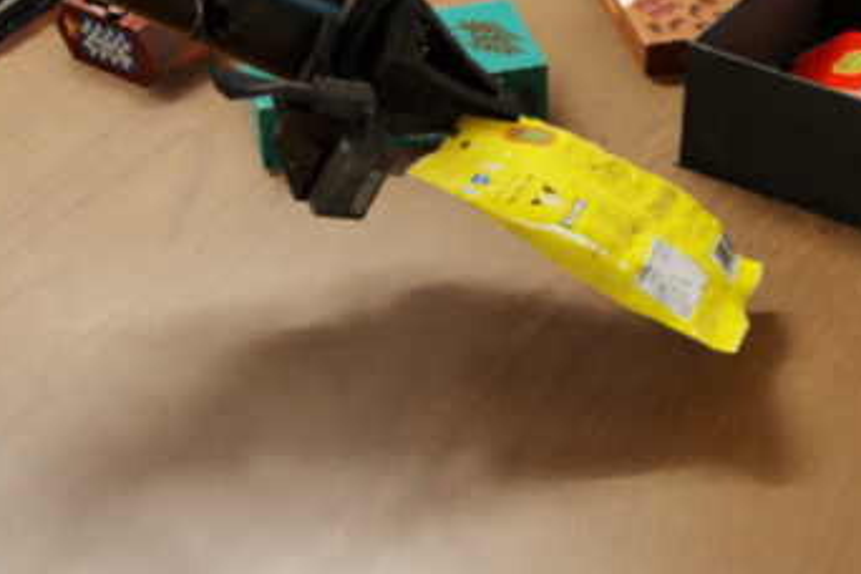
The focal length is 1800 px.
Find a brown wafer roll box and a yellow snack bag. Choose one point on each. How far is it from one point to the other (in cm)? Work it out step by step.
Brown wafer roll box: pixel (648, 1), depth ≈ 109.6 cm
Yellow snack bag: pixel (668, 250), depth ≈ 82.6 cm
Difference across the image ≈ 15.2 cm
Depth difference = 109.6 - 82.6 = 27.0 cm
Total distance = √(difference across the image² + depth difference²) = √(15.2² + 27.0²) = 31.0 cm
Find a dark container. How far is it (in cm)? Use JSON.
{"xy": [751, 129], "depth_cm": 95.4}
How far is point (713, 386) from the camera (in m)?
0.850
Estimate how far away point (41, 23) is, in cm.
110.1
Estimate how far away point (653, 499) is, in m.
0.790
